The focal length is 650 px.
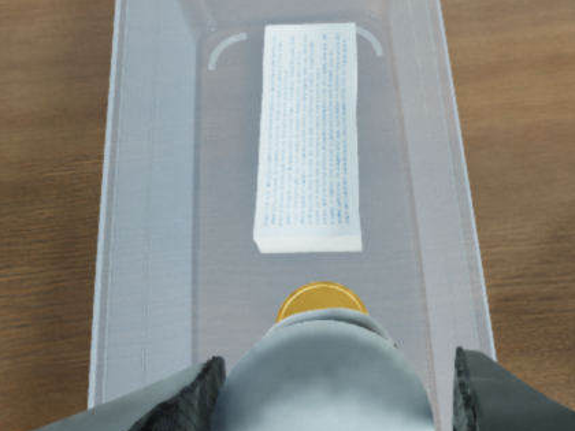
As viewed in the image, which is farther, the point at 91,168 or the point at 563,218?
the point at 91,168

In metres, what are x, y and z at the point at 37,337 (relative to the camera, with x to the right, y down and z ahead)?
(-0.123, 0.061, 0.334)

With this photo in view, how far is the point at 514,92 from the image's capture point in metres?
0.35

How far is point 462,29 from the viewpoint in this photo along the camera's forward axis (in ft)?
1.22

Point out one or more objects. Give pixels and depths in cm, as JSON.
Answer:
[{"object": "white medicine box", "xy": [315, 95], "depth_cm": 33.3}]

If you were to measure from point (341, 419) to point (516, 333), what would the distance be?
0.808ft

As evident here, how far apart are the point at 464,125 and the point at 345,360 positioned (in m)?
0.29

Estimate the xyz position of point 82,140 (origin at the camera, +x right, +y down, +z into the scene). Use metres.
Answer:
(-0.113, -0.042, 0.373)

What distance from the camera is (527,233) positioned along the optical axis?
0.32 meters

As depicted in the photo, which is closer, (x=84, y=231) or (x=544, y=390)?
(x=544, y=390)

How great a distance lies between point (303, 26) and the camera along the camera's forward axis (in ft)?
1.14

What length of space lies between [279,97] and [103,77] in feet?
0.38

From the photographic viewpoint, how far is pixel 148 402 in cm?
6.8

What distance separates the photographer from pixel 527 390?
0.07m

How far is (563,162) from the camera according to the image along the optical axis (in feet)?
1.09

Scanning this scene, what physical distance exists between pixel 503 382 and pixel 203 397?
36 millimetres

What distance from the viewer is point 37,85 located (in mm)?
390

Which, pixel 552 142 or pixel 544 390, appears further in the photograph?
pixel 552 142
